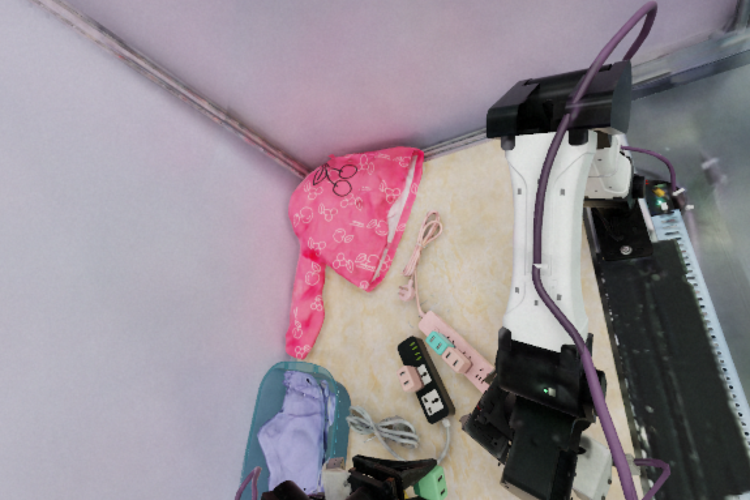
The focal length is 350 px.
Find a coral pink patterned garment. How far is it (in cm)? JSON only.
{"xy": [342, 204], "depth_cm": 97.1}
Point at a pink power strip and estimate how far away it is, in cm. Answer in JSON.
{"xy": [428, 323], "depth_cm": 72.6}
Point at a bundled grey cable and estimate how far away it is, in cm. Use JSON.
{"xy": [402, 430], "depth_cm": 68.4}
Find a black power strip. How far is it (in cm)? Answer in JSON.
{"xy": [437, 407], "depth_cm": 65.0}
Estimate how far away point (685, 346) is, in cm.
51.4
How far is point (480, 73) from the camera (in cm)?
76.3
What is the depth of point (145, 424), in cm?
65.2
